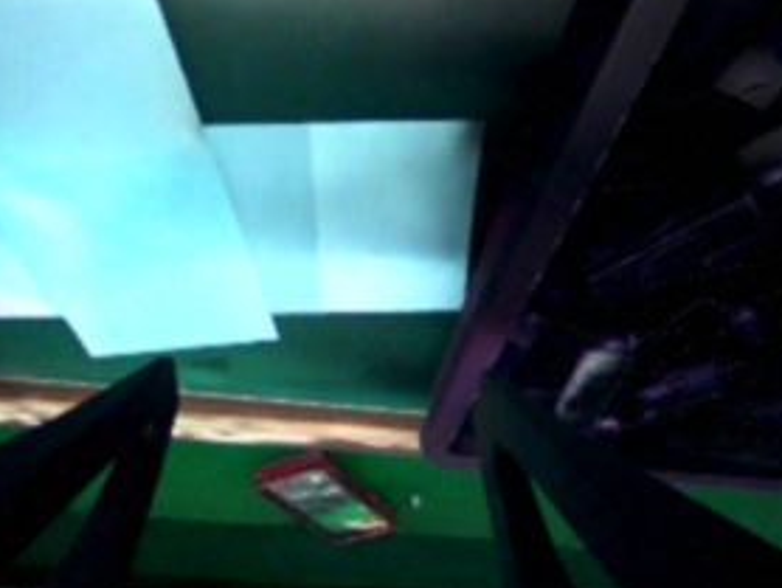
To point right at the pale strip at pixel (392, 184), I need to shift 0.020 m right and 0.022 m up.
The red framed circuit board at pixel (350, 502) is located 0.265 m from the end effector's fingertips.
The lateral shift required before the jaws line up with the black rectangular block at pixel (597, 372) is 0.092 m right.
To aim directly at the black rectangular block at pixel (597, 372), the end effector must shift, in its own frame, down.
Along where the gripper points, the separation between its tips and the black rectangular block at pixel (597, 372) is 0.047 m.
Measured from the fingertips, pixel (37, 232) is 0.140 m away.
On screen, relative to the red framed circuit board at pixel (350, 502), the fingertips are higher.
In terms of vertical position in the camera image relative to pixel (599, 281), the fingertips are further down.
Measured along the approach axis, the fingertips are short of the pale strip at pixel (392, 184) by 0.078 m.
